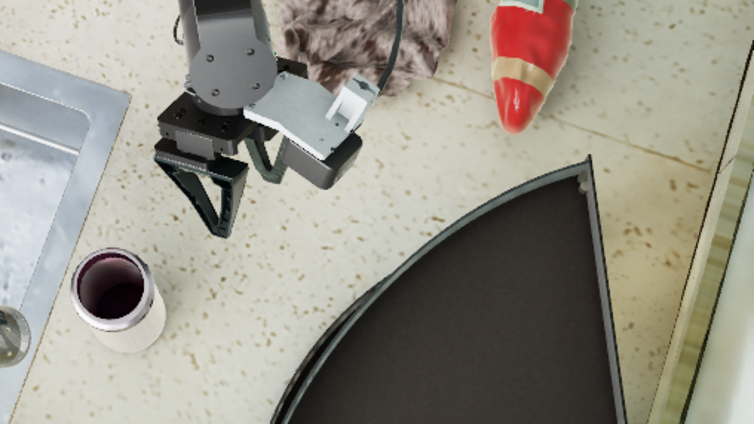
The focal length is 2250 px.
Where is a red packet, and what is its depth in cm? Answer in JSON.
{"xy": [527, 76], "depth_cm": 176.4}
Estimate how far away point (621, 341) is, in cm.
179.3
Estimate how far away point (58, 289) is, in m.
1.824
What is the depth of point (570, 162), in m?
1.827
